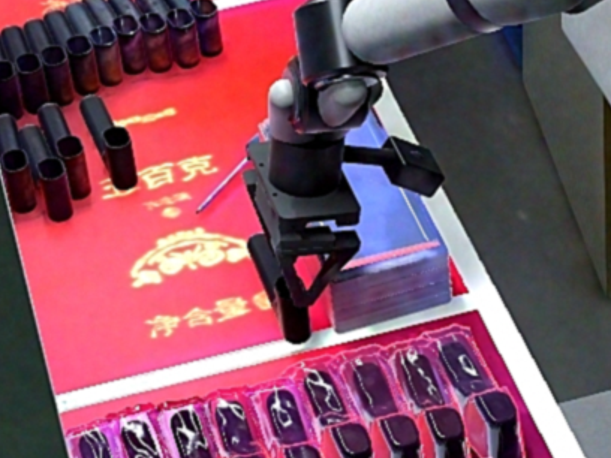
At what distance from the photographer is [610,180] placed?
300.9 cm

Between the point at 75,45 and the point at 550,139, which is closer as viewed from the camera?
the point at 75,45

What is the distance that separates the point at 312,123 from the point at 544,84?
152.8 cm

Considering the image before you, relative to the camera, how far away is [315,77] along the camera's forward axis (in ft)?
5.87

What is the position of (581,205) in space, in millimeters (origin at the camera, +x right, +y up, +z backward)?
(351, 29, -3192)

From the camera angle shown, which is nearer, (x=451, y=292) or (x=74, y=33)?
(x=451, y=292)

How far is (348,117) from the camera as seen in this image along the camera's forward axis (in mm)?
1832

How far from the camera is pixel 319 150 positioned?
1.89m

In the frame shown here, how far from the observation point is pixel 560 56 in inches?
125.63

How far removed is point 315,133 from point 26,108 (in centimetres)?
48.0

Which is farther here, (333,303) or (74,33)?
(74,33)

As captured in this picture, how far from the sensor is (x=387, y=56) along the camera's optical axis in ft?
5.76

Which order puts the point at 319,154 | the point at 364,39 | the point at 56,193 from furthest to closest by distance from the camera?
the point at 56,193, the point at 319,154, the point at 364,39

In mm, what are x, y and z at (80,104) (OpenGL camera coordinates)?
(-205, 114, -2281)

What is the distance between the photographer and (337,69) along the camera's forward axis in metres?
1.78

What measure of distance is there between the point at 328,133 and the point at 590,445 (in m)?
0.86

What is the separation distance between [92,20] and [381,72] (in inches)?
25.28

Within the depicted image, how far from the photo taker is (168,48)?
231.8 cm

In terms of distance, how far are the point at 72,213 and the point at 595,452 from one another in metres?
0.73

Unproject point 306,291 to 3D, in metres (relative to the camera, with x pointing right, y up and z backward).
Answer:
(0.001, -0.049, -1.966)

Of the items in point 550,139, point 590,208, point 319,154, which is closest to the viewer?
point 319,154

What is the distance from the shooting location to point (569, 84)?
315.9 centimetres

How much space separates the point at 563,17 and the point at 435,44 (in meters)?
0.50
